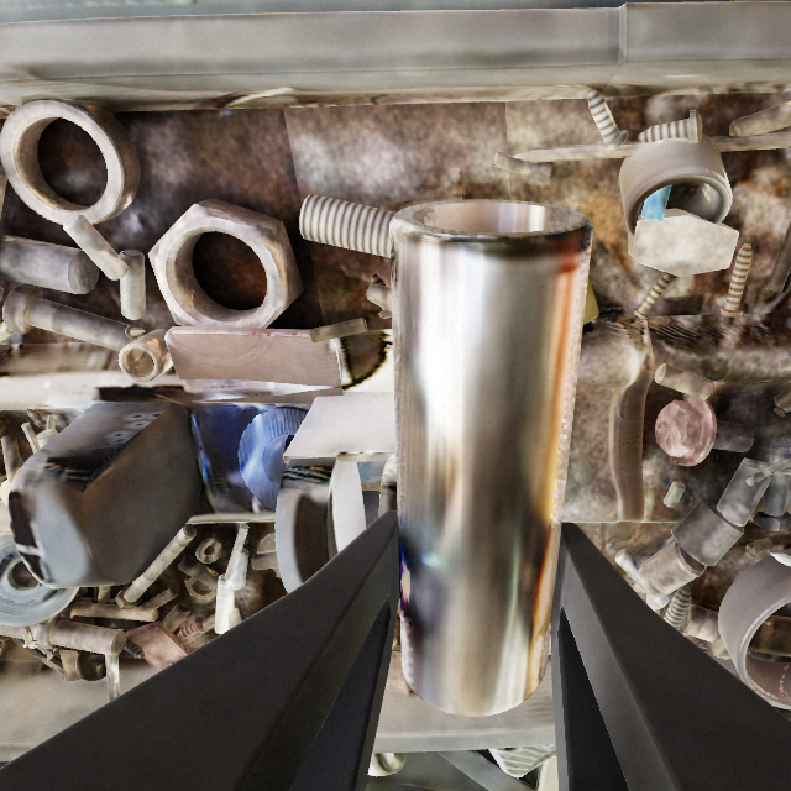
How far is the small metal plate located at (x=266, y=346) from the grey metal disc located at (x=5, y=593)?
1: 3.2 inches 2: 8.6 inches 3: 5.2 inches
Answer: 3: 5.2 inches
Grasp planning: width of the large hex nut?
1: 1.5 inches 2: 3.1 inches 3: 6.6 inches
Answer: 1: 1.5 inches
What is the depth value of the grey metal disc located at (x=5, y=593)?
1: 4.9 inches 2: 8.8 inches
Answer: 2: 8.8 inches
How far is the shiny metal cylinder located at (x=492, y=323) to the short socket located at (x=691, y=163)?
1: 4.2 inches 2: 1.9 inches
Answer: 1: 4.2 inches
